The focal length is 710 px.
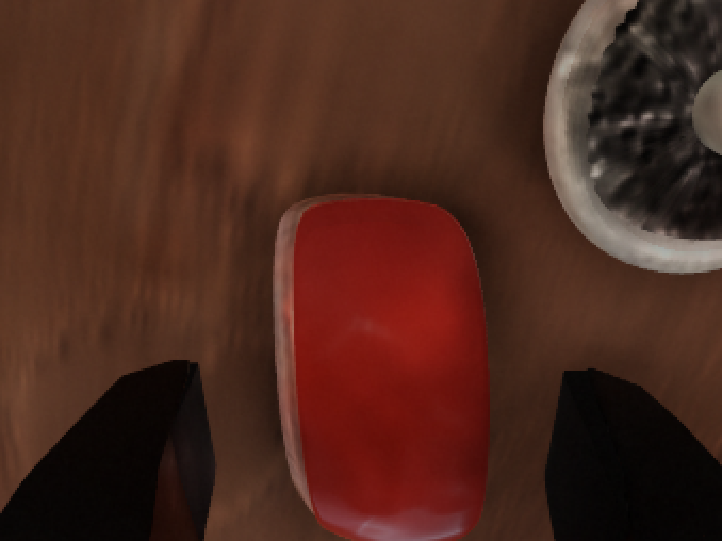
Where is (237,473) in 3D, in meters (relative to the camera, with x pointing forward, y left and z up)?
(0.137, 0.025, -0.041)

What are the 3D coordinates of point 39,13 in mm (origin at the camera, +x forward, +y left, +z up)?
(97, 49, 41)

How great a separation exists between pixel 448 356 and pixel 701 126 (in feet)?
0.149

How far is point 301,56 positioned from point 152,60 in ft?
0.074

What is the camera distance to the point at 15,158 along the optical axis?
0.351 ft

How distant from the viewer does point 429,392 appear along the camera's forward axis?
0.301 feet

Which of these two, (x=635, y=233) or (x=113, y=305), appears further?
(x=113, y=305)

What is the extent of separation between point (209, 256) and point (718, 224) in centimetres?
8.0

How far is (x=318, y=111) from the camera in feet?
0.345

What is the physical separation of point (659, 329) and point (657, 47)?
5.8 cm

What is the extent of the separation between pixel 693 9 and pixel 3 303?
0.121m

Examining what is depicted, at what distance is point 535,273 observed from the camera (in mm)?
117

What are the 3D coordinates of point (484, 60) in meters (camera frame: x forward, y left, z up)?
(0.101, -0.018, 0.032)

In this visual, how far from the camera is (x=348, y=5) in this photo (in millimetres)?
98

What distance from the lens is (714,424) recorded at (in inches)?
5.20

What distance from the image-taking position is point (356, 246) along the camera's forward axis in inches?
3.66

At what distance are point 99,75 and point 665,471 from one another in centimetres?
9.6

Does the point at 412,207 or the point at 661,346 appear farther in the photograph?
the point at 661,346

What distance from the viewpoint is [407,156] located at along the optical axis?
0.355 feet

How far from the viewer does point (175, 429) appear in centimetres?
8.4
